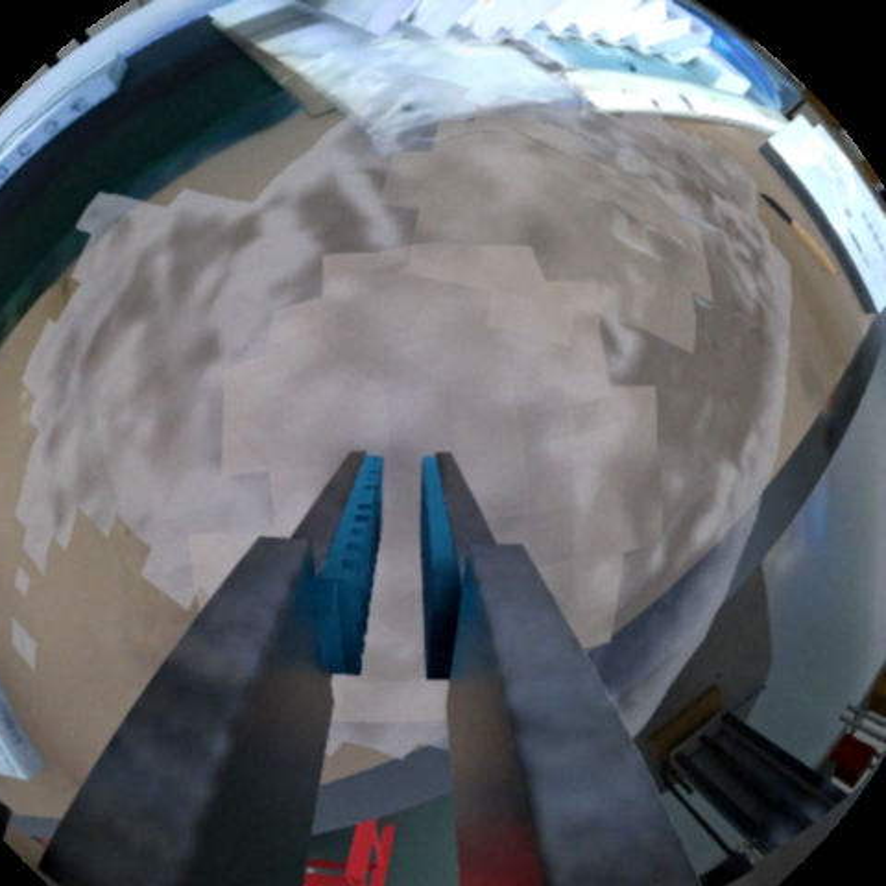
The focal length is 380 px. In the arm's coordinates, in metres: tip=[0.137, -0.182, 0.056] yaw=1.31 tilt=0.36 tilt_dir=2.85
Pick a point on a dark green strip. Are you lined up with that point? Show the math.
Dark green strip: pixel (150, 135)
Going straight down, the gripper lands at: (401, 484)
Error right in the picture ~ -0.211 m
Error up in the picture ~ 0.264 m
Picture right, in the arm's axes = (cos(yaw), sin(yaw)) = (cos(1.31), sin(1.31)) = (0.258, 0.966)
Picture up, in the arm's axes = (-sin(yaw), cos(yaw)) = (-0.966, 0.258)
Move = error right * picture right + error up * picture up = -0.211 * (0.258, 0.966) + 0.264 * (-0.966, 0.258) = (-0.309, -0.136) m
Target = tip + move = (0.137, -0.182) + (-0.309, -0.136) = (-0.172, -0.318) m
Length of the move = sqrt((-0.309)**2 + (-0.136)**2) = 0.338 m
Lined up (within 0.02 m)? 0.338 >= 0.02, so no
